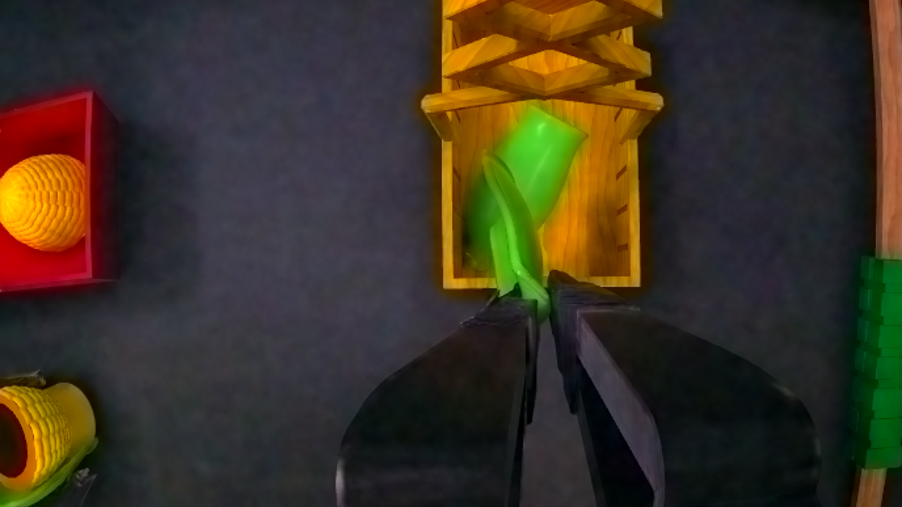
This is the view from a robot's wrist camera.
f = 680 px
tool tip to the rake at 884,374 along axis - 1 in
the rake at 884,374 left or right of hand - Right
